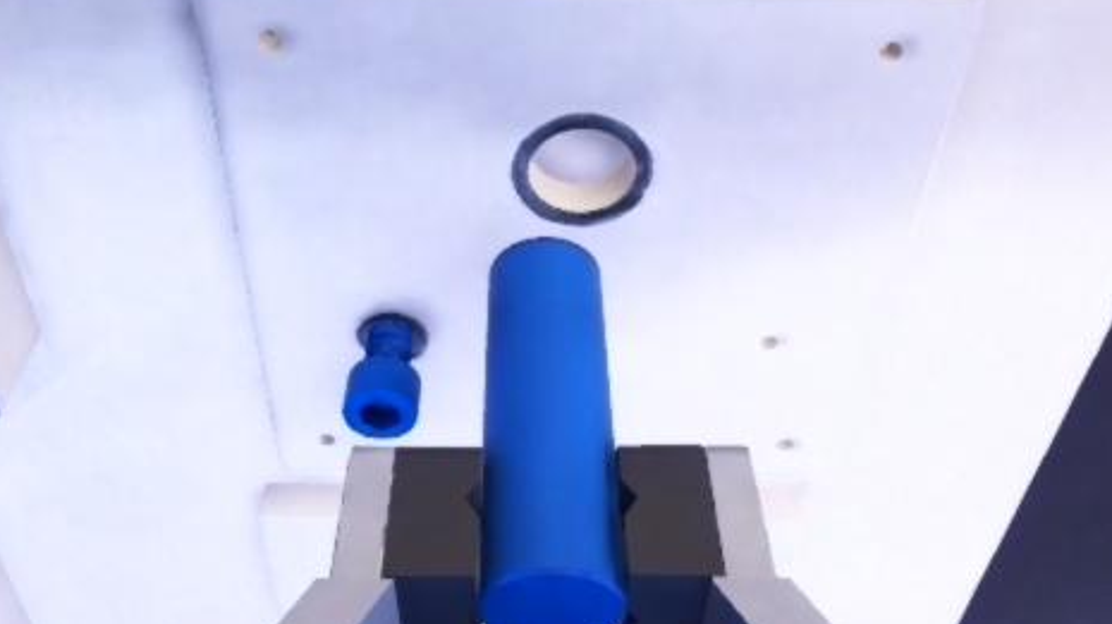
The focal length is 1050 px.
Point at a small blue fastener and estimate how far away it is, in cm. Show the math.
Pixel: (376, 407)
Endpoints: (381, 320), (381, 439)
Span in pixels = 439 - 320 = 119 px
Actual span ~ 2.1 cm
Distance = focal length * actual span / span in pixels = 1050 * 2.1 / 119 = 18.5 cm
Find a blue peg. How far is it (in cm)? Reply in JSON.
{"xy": [560, 326], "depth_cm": 12.8}
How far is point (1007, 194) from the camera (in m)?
0.180
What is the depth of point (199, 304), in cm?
19.4
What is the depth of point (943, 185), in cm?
17.8
